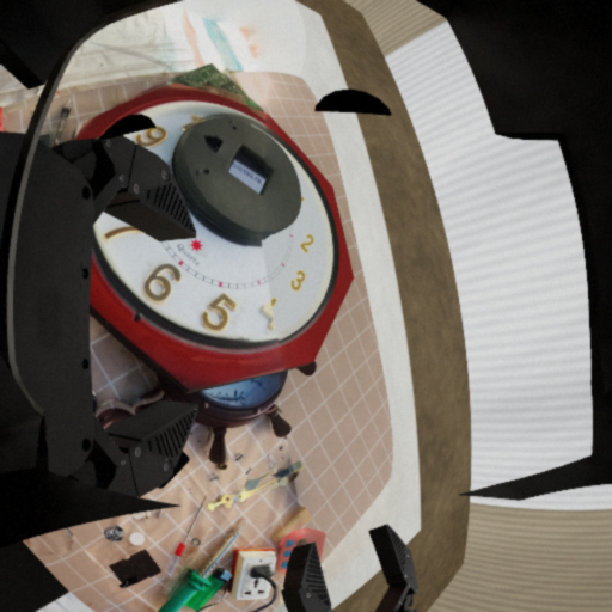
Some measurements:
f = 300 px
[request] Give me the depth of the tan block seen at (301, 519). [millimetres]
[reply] 380 millimeters.
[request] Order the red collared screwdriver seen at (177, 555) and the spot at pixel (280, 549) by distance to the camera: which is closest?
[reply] The red collared screwdriver seen at (177, 555).
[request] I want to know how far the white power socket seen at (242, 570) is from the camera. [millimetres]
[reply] 295 millimeters.
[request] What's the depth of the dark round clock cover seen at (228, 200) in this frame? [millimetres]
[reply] 343 millimeters.
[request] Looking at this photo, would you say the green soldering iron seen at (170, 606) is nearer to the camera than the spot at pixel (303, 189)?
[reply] Yep.
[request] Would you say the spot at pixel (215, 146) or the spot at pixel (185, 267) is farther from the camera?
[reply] The spot at pixel (215, 146).
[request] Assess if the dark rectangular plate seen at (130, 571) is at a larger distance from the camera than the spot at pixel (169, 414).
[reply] Yep.
